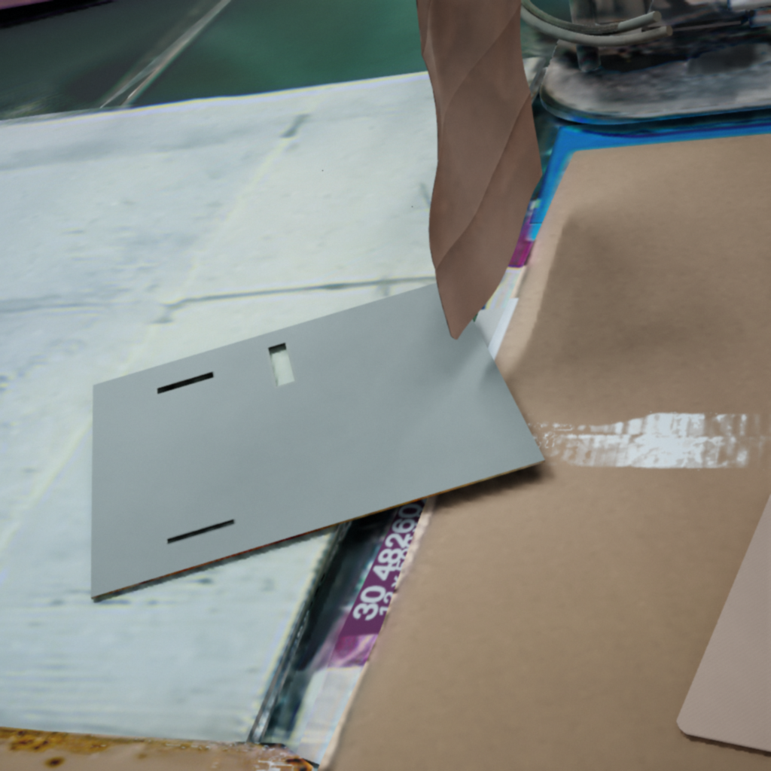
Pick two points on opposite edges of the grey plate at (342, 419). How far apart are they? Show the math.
True size: about 21.1 cm
Edges: (91, 492), (498, 369)
Size in the image = sqrt((498 - 91)^2 + (492 - 369)^2) = 425 px
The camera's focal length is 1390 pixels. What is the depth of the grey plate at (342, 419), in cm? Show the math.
Depth = focal length * true size / size in the image = 1390 * 21.1 / 425 = 69.0 cm
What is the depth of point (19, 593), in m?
0.635
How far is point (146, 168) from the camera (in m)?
1.059
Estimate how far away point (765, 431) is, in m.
0.618
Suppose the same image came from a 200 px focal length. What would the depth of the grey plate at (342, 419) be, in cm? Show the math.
Depth = focal length * true size / size in the image = 200 * 21.1 / 425 = 9.9 cm
